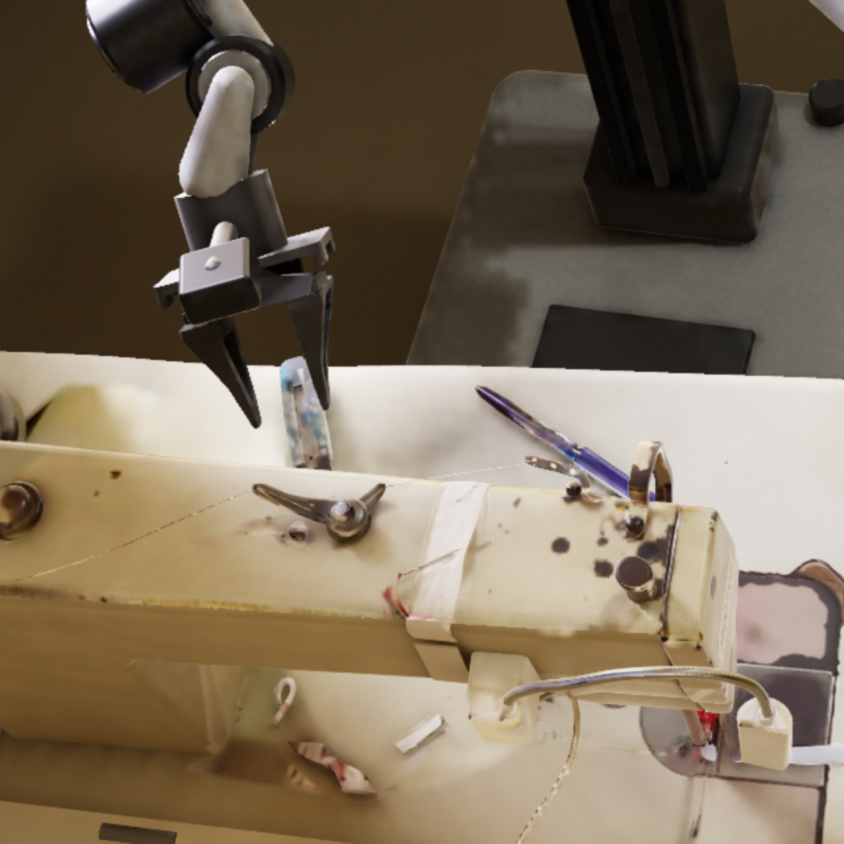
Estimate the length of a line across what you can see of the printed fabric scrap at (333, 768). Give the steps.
True size ≈ 5.6 cm
Edge pixels: (292, 741), (372, 795)
Size in the image = √((372 - 292)² + (795 - 741)²) = 97 px
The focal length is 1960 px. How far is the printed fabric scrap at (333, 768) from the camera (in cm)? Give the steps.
Depth = focal length · true size / size in the image = 1960 · 5.6 / 97 = 113.2 cm
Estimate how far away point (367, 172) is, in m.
2.263
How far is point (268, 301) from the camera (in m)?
1.136
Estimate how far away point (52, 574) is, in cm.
93.8
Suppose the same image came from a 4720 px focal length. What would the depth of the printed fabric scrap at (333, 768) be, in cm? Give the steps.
Depth = focal length · true size / size in the image = 4720 · 5.6 / 97 = 272.5 cm
